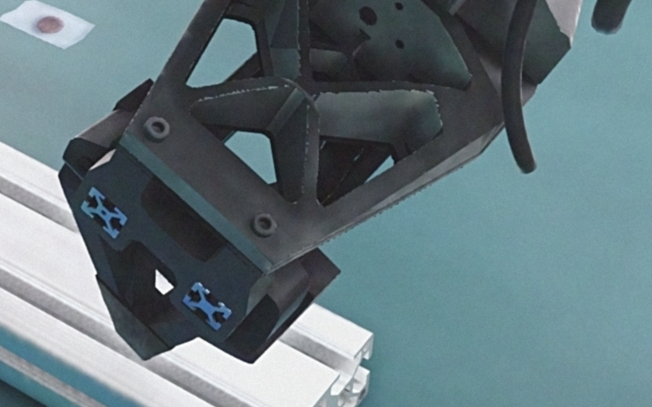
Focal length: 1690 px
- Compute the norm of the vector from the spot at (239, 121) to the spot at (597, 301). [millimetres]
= 233
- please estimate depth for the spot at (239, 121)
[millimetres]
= 349
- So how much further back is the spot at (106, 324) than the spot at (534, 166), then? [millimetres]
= 156
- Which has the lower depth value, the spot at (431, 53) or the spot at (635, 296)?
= spot at (431, 53)
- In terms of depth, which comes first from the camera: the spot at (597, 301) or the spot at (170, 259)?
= spot at (170, 259)
